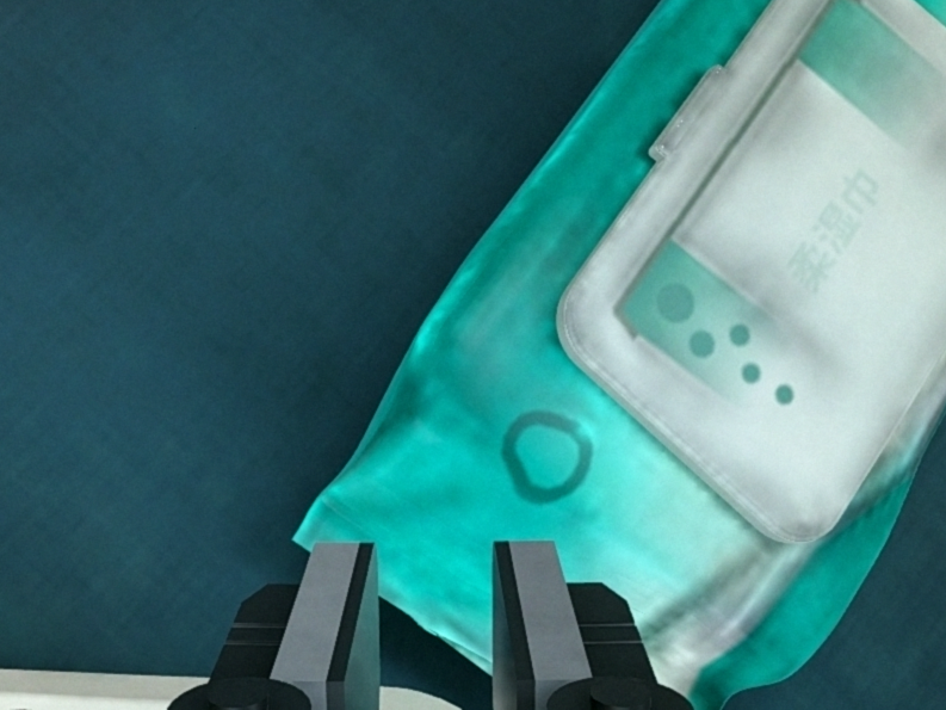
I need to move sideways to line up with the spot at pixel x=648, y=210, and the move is 38 mm right.
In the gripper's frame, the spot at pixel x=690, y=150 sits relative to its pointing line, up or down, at 44 mm up.
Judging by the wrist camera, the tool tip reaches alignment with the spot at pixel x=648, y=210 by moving up.
